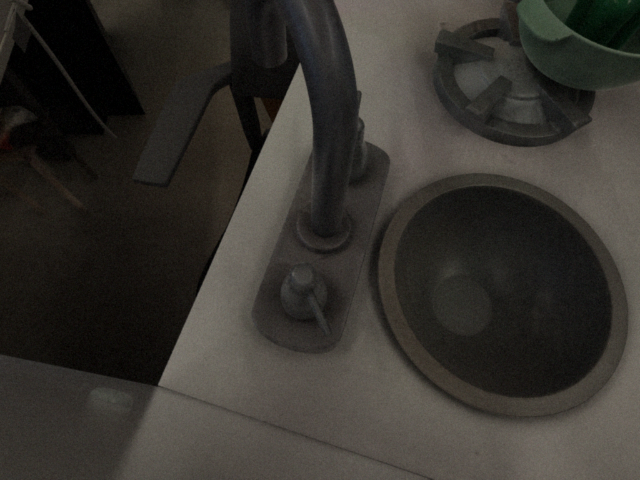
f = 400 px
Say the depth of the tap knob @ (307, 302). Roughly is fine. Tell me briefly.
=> Approximately 0.22 m.
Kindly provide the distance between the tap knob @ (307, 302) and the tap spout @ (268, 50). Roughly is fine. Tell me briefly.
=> Approximately 0.14 m.
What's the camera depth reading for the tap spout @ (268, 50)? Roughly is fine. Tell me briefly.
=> 0.22 m, roughly.
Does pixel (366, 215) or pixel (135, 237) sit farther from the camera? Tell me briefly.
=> Pixel (135, 237), I'd say.
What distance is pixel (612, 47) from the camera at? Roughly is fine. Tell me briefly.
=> 0.29 m or so.
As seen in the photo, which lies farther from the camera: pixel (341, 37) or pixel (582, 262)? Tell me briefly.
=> Pixel (582, 262) is more distant.
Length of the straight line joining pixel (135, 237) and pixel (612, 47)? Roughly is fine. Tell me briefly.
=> About 1.24 m.
